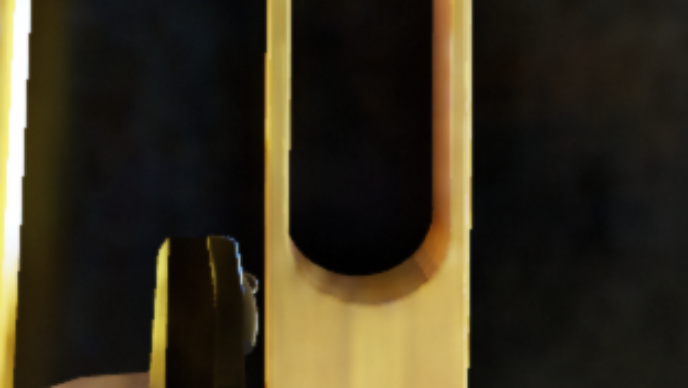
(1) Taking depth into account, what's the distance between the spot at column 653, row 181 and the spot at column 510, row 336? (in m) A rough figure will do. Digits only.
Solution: 0.03
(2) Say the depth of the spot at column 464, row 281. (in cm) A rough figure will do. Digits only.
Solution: 20
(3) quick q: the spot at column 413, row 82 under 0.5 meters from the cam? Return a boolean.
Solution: True
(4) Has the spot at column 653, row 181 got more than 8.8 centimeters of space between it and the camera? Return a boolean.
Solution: True
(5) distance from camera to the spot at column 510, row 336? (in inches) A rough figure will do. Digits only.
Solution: 9
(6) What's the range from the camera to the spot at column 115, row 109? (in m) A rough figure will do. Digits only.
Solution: 0.21
